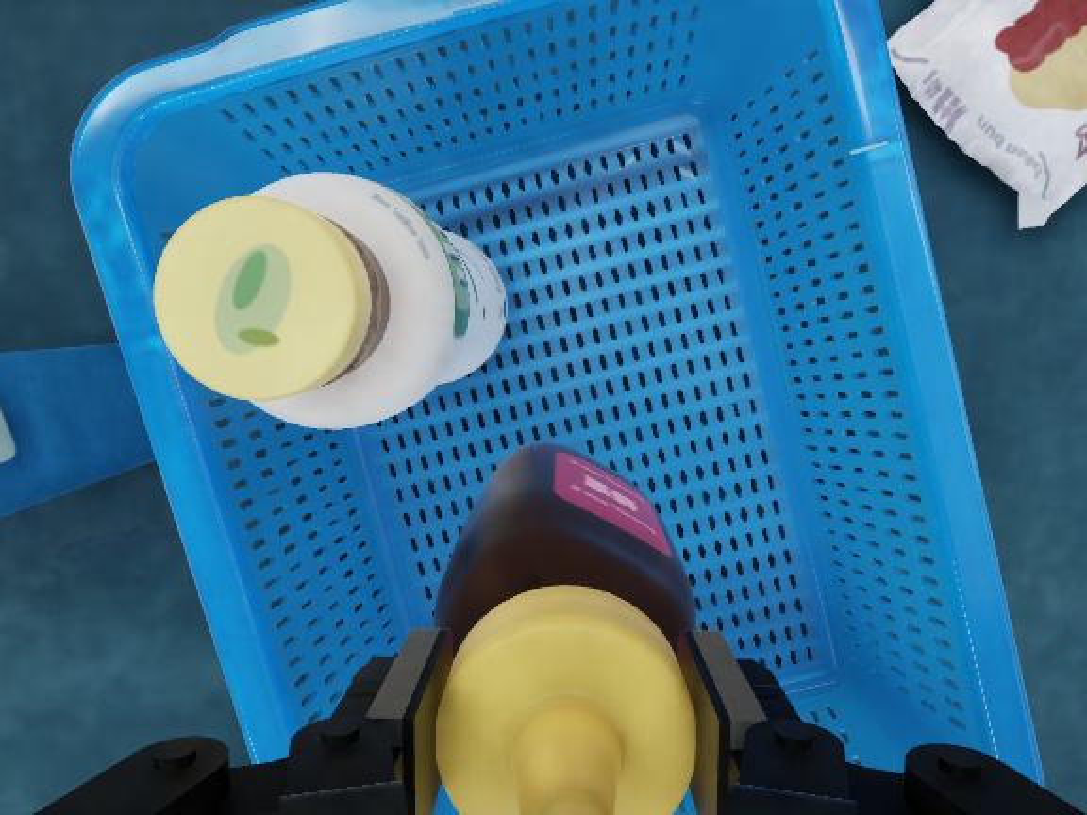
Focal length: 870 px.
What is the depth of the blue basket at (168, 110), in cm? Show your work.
True size ~ 26.8 cm
Edges: (170, 503), (948, 337)
Size in the image = sqrt((948 - 170)**2 + (503 - 337)**2) = 796 px
Depth = focal length * true size / size in the image = 870 * 26.8 / 796 = 29.3 cm
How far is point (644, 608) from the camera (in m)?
0.158
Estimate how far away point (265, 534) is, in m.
0.321
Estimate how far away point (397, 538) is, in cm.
40.1
